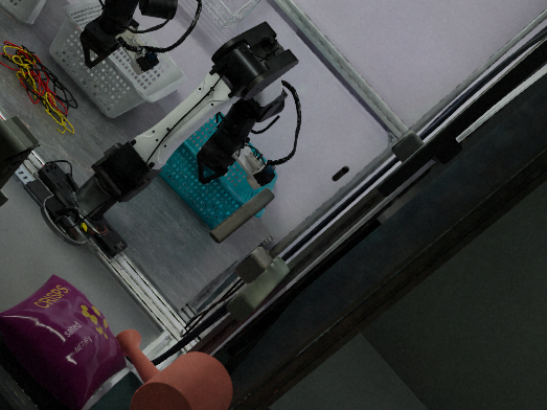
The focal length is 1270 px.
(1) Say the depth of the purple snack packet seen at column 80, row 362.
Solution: 5.7ft
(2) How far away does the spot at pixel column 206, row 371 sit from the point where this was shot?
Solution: 5.9ft
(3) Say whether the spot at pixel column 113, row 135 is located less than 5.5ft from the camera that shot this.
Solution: no
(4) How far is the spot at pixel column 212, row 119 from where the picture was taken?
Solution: 9.5ft
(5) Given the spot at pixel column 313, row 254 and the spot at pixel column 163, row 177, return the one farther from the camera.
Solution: the spot at pixel column 163, row 177
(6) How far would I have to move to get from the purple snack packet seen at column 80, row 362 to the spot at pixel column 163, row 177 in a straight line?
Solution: 3.1ft
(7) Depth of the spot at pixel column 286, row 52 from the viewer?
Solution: 7.2ft
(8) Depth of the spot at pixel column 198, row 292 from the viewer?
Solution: 7.9ft
